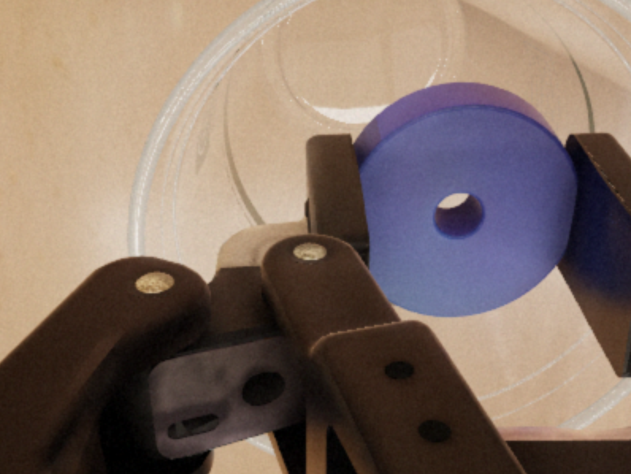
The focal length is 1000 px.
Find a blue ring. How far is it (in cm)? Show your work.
Location: (525, 187)
Edges: (455, 82), (484, 312)
Apparent size = sqrt((484 - 455)**2 + (312 - 82)**2) = 232 px
Physical size ~ 3.8 cm
Depth = focal length * physical size / apparent size = 1000 * 3.8 / 232 = 16.4 cm
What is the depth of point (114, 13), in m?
0.241
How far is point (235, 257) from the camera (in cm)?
12.7
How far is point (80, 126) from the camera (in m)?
0.255
